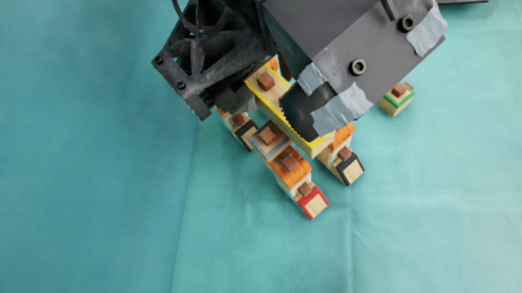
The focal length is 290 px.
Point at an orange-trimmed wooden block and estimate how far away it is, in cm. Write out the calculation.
Location: (285, 161)
Opposite edges: (270, 170), (294, 149)
Size in pixels = √((294 - 270)² + (170 - 149)²) = 32 px
Real size ≈ 3.5 cm
Distance from the camera = focal length · real size / size in pixels = 290 · 3.5 / 32 = 31.7 cm
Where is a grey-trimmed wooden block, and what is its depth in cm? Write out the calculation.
Location: (267, 137)
Opposite edges: (257, 151), (281, 130)
Size in pixels = √((281 - 257)² + (151 - 130)²) = 32 px
Real size ≈ 3.3 cm
Distance from the camera = focal length · real size / size in pixels = 290 · 3.3 / 32 = 29.9 cm
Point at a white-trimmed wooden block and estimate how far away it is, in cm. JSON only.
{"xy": [325, 161], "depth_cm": 37.1}
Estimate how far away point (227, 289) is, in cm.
35.6
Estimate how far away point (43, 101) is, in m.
0.233
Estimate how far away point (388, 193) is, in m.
0.364
